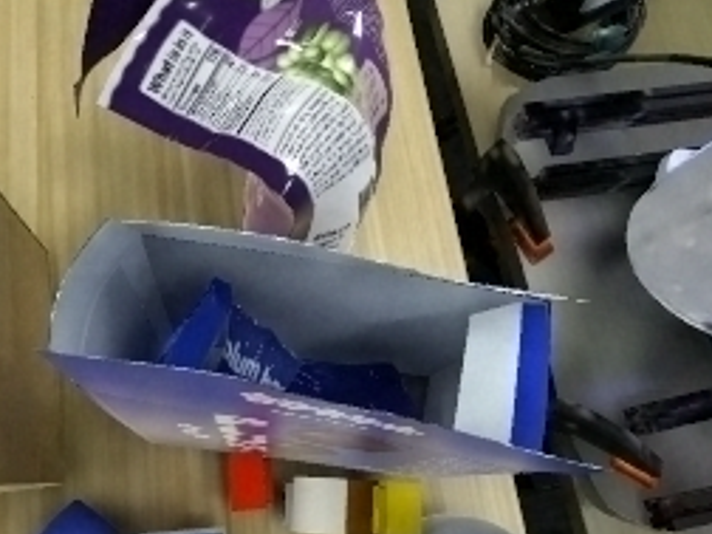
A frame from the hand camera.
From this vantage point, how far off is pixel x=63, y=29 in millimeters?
roughly 396mm
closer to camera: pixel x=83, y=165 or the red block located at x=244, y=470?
the red block located at x=244, y=470
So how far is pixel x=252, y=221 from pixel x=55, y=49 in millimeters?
roughly 223mm
